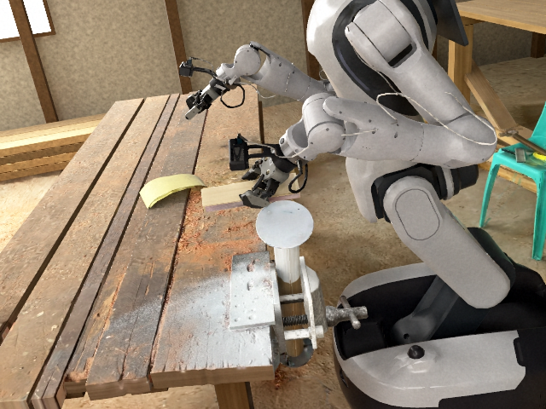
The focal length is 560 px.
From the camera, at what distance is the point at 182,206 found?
1.74 m

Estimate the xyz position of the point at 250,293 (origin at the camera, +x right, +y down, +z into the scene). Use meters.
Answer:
(-0.051, 0.202, 1.273)

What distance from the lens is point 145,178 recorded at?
2002 mm

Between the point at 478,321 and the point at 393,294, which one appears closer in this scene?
the point at 478,321

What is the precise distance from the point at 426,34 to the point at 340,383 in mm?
1068

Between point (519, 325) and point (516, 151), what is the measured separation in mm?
1051

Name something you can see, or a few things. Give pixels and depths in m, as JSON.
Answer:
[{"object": "yellow-green curved sheet", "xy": [165, 188], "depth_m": 1.788}, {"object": "bench vise", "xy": [320, 319], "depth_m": 1.304}, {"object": "turquoise plastic chair", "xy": [506, 158], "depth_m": 2.550}]

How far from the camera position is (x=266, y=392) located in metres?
2.01

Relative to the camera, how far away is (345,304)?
1.46 metres

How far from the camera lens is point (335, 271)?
8.620ft

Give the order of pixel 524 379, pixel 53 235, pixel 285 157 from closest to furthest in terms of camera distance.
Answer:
pixel 285 157 → pixel 524 379 → pixel 53 235

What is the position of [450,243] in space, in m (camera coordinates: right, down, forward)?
(0.478, 0.104, 1.510)

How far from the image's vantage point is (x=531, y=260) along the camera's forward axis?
250.5 centimetres

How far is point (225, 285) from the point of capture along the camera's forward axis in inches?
52.38

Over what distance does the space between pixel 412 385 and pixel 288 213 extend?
25.10 inches

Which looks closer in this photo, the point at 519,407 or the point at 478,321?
the point at 519,407

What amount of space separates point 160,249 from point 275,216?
414 mm

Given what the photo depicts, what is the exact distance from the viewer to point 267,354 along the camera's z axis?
1.10 meters
